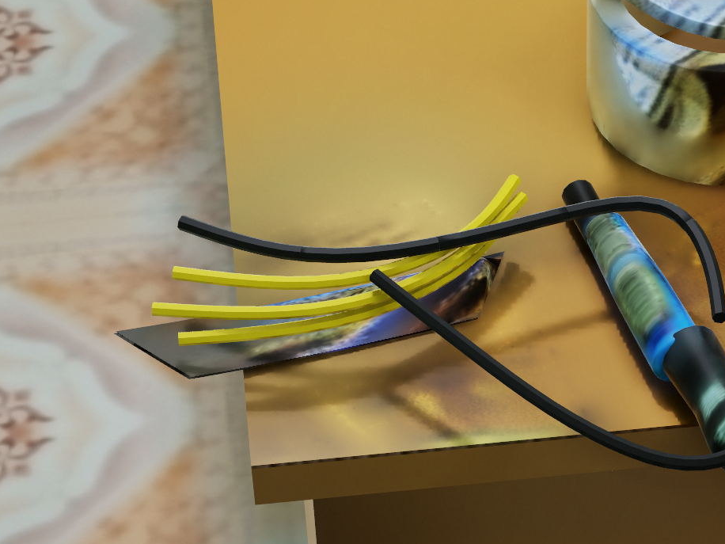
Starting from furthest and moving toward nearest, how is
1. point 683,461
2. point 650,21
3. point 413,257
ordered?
point 650,21, point 413,257, point 683,461

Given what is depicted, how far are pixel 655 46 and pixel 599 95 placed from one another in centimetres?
4.1

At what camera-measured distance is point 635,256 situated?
100.7 cm

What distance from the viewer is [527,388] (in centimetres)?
95.4

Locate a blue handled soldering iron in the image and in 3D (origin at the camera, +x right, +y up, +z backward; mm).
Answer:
(716, 392), at (108, -37, -960)

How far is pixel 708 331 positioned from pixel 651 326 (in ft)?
0.059

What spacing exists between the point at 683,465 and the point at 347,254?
0.130 meters

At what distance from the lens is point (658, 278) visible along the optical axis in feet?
3.281

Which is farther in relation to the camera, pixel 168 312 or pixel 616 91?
pixel 616 91

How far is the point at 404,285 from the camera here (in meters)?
0.990

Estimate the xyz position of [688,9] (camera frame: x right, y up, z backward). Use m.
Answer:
(0.108, 0.087, -1.047)

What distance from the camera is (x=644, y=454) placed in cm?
93.6

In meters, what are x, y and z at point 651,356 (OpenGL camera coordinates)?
(0.090, -0.026, -0.982)

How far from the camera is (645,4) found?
1.045m

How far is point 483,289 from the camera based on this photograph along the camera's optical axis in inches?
40.06

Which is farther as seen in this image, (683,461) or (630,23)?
(630,23)

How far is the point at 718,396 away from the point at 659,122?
12.3cm

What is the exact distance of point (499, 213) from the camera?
1.014 m
